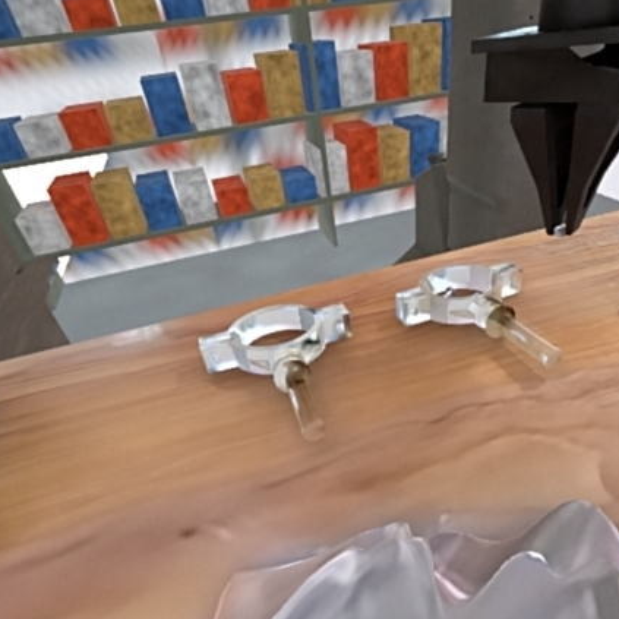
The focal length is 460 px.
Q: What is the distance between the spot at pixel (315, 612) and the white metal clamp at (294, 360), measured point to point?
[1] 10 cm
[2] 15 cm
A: 2
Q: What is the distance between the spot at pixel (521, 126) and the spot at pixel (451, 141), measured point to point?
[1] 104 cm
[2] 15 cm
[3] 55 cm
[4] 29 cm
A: 3
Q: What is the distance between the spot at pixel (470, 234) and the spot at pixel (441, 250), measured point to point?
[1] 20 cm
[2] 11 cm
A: 1
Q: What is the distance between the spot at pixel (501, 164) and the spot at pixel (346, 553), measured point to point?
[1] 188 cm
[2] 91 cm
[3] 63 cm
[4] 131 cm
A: 3
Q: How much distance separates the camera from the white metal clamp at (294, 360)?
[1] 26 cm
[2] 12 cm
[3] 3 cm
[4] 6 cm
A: 1
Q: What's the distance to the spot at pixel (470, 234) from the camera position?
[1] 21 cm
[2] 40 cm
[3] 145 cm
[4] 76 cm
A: 4
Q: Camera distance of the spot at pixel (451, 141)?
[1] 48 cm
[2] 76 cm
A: 2
